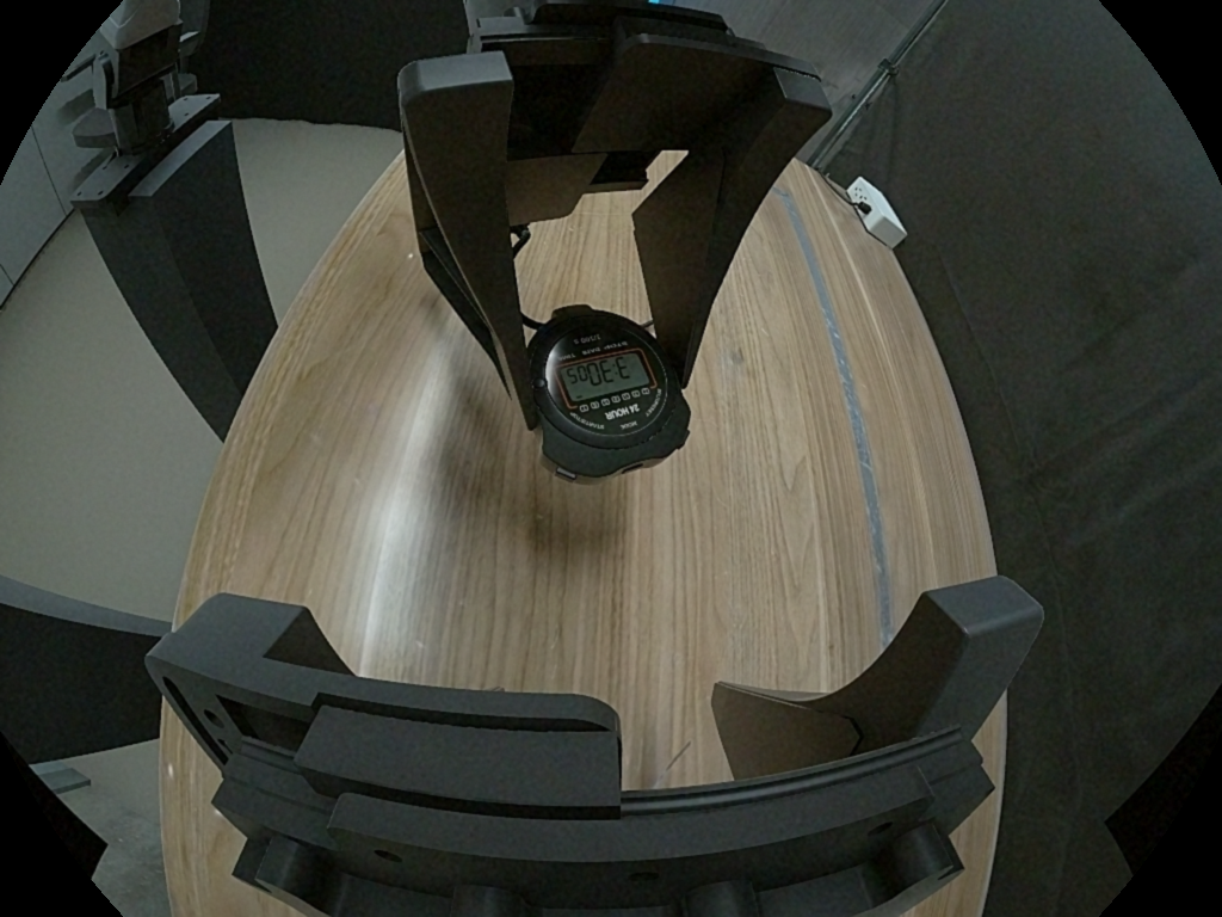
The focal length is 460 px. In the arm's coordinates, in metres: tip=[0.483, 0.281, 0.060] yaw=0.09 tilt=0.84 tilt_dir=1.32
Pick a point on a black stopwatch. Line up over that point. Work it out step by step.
Black stopwatch: pixel (602, 435)
Going straight down, the gripper lands at: (553, 684)
Gap right in the picture ≈ -0.010 m, ignoring height (the point only appears right of the landing spot because of the viewpoint)
Gap up in the picture ≈ 0.087 m
Picture right, in the arm's axes = (cos(yaw), sin(yaw)) = (cos(0.09), sin(0.09)) = (0.996, 0.090)
Picture up, in the arm's axes = (-sin(yaw), cos(yaw)) = (-0.090, 0.996)
Move = gap right × picture right + gap up × picture up = -0.010 × (0.996, 0.090) + 0.087 × (-0.090, 0.996) = (-0.018, 0.086) m
Target = tip + move = (0.483, 0.281) + (-0.018, 0.086) = (0.465, 0.367) m
Length of the move = √((-0.018)² + 0.086²) = 0.088 m
Lined up before moving (within 0.02 m)? 0.088 ≥ 0.02, so no
